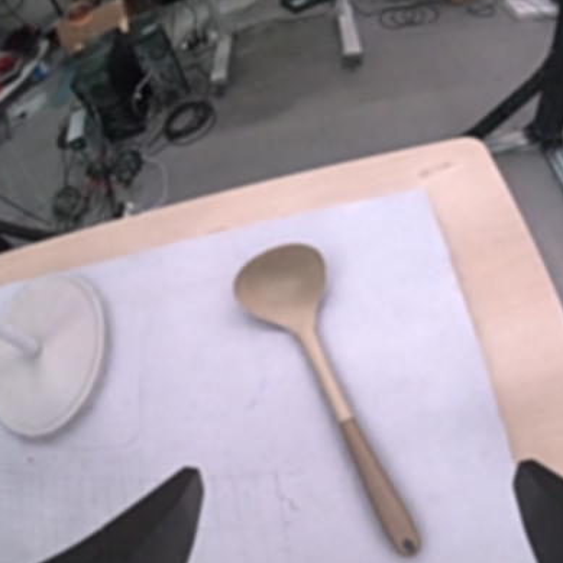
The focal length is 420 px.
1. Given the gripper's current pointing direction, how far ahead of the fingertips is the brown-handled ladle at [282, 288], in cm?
Something like 30.7 centimeters.
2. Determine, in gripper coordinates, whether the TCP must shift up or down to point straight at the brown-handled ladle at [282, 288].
Move down.
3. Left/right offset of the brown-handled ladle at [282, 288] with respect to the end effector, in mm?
Around 59 millimeters left.
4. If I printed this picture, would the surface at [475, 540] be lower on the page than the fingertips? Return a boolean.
True.
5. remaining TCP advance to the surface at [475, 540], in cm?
Approx. 13.0 centimeters.
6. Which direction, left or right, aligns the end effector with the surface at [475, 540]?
It's right for the surface at [475, 540].
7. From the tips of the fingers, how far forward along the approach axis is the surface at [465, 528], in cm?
Roughly 13.8 centimeters ahead of the tips.
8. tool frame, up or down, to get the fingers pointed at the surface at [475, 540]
It's down.
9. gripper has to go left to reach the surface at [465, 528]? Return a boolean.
False
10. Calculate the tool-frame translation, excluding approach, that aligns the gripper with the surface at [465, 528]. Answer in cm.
Go 9.7 centimeters right and 20.2 centimeters down.
